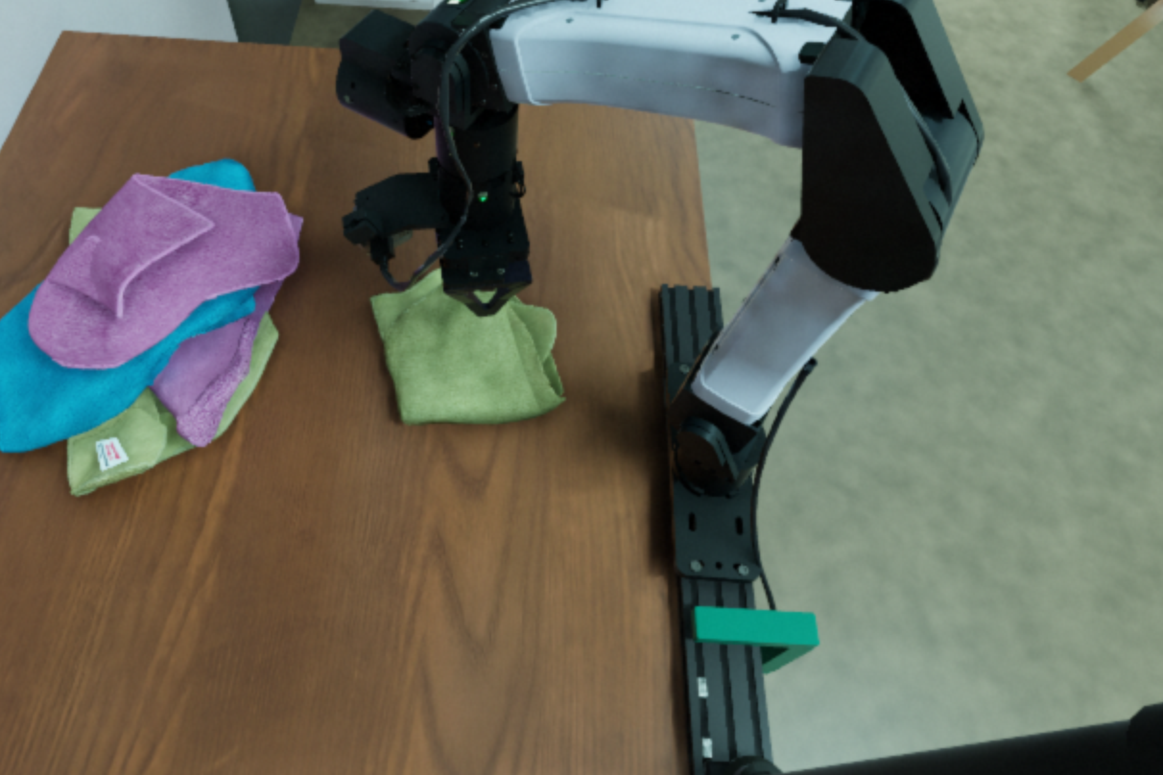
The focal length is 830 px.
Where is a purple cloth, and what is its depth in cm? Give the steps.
Pixel: (131, 307)
Edge pixels: (28, 322), (273, 191)
Span in pixels = sqrt((273 - 28)^2 + (322 - 191)^2) = 278 px
Real span: about 25.8 cm
Depth = focal length * real span / span in pixels = 830 * 25.8 / 278 = 77.0 cm
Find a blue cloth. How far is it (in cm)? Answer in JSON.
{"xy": [50, 399], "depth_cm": 73.5}
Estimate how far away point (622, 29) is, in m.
0.421
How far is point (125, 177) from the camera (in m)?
0.925
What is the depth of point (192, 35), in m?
1.486
